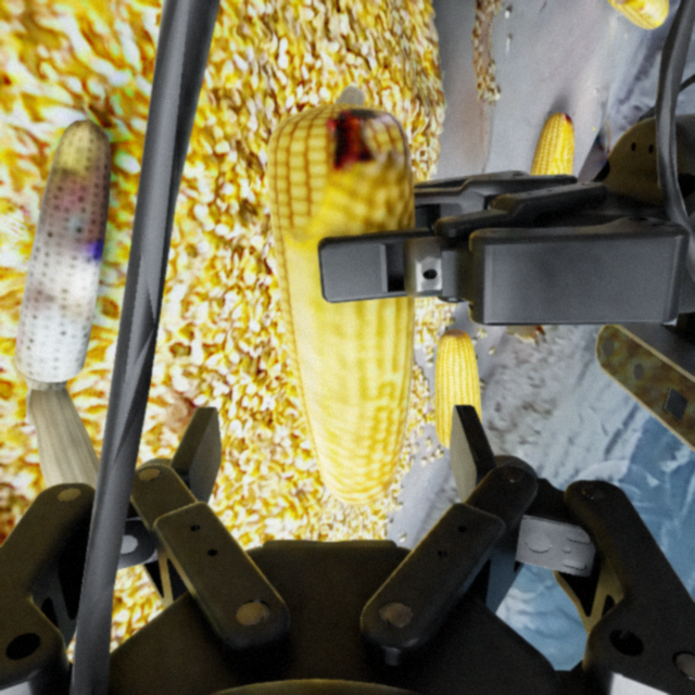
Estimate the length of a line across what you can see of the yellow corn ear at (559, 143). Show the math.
True size ≈ 4.5 cm
Opposite edges: (536, 143), (574, 143)
Size in pixels = 574 − 536 = 38 px
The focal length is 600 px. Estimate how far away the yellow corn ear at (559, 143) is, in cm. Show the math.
Distance from the camera = focal length × true size / size in pixels = 600 × 4.5 / 38 = 71.1 cm
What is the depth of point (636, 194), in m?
0.22
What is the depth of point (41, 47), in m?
0.27
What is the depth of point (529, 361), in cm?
80.4
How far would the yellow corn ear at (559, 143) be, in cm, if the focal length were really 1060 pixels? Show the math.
Distance from the camera = focal length × true size / size in pixels = 1060 × 4.5 / 38 = 125.5 cm
